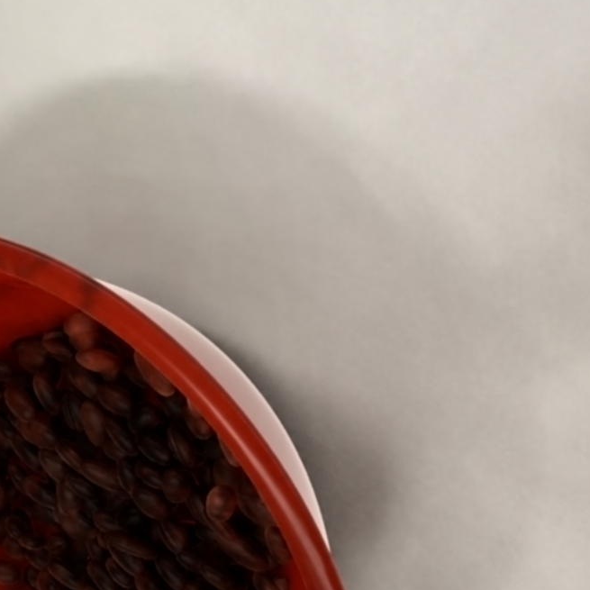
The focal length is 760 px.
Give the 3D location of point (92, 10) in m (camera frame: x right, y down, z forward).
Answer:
(-0.047, -0.066, 0.171)

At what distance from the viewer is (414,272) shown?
0.162m

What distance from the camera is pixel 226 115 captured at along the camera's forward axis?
0.166 metres

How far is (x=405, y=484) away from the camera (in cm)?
17.6

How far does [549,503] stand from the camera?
0.165 metres

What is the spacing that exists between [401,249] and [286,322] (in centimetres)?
3.1

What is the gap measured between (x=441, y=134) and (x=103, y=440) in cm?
10.9

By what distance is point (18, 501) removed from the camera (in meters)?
0.217

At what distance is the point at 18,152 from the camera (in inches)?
7.43

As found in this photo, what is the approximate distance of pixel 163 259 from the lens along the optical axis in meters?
0.182

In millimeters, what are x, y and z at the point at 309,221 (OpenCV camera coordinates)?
(3, -16, 167)

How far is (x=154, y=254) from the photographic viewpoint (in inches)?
7.19

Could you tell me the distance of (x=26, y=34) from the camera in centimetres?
17.9

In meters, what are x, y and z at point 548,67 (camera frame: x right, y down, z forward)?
(0.045, -0.041, 0.143)
